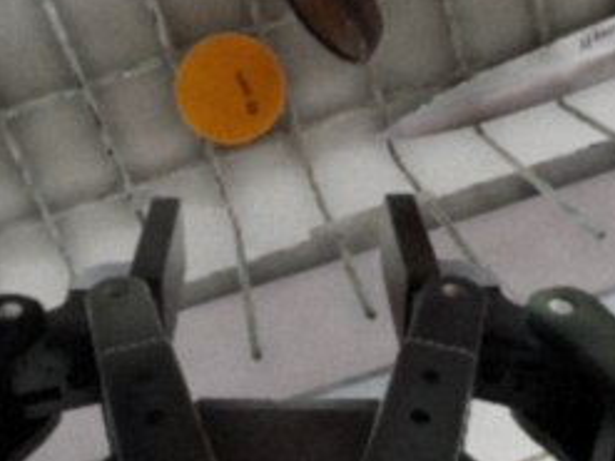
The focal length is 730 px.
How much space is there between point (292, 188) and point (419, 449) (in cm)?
20.9

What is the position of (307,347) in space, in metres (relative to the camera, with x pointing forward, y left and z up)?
(0.220, 0.000, -0.034)

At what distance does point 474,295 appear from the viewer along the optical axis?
0.140 m

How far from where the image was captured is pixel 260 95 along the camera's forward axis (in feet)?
0.814

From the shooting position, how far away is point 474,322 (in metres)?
0.133

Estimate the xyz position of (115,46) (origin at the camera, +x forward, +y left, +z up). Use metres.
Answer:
(0.270, 0.073, 0.070)

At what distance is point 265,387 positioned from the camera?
0.679ft

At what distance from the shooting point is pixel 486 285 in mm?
151

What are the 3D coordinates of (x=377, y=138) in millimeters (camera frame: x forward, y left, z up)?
(289, -27, 37)

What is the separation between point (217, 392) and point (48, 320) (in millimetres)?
81

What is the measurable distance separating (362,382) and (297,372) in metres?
0.027

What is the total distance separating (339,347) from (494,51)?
0.147 m

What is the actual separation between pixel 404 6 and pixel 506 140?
74mm

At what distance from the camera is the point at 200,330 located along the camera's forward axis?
0.251 meters

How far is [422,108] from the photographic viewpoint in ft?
0.935

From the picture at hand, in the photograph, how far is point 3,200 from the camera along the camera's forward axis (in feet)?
0.946

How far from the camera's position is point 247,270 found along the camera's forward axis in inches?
10.43
